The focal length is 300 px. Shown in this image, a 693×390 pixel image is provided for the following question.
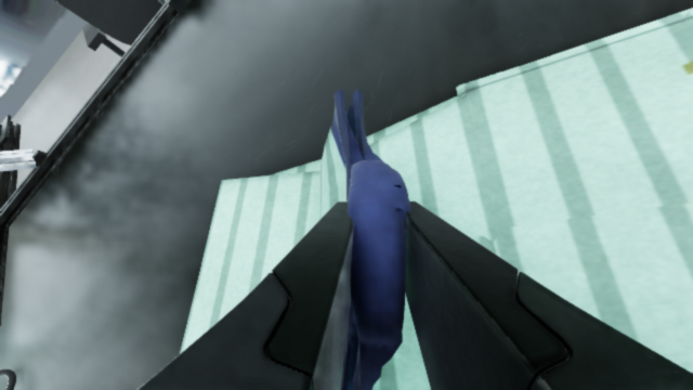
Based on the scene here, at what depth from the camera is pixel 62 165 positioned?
1.390 feet

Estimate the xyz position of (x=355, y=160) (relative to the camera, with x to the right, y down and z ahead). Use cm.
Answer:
(0.3, -1.0, 8.9)

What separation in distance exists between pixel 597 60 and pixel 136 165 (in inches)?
15.03

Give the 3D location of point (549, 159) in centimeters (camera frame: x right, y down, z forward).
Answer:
(8.5, -1.5, 12.6)

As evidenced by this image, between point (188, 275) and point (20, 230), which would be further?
point (20, 230)

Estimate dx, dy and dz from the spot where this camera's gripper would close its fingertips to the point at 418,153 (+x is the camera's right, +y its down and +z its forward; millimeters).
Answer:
(30, -29, 74)

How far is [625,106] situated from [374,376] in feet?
0.457

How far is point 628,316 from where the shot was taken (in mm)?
98

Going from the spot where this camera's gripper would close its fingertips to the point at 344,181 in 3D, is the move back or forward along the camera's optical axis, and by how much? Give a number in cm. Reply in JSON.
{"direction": "forward", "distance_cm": 3.0}

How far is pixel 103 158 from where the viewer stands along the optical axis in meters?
0.364

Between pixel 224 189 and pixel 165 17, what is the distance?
350 mm

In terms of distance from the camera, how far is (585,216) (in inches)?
4.45

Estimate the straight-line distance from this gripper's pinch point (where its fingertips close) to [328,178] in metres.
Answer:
0.051

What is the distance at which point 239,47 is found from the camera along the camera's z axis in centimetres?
30.2

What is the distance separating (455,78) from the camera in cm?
17.2

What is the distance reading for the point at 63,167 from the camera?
0.419 metres

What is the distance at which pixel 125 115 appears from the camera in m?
0.380

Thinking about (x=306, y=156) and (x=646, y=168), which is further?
(x=306, y=156)

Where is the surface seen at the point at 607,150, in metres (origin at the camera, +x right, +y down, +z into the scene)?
(0.102, -0.018, 0.117)

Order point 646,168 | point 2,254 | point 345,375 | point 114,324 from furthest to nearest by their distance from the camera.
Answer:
point 2,254
point 114,324
point 646,168
point 345,375

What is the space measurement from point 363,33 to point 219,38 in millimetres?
194

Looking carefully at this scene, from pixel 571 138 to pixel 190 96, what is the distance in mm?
330

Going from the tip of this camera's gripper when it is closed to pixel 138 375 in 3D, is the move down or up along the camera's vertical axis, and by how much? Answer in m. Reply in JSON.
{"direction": "down", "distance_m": 0.119}

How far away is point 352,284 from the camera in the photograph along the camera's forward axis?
63mm

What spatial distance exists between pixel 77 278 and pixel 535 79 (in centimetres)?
40.8

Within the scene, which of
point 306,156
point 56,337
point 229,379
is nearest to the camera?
point 229,379
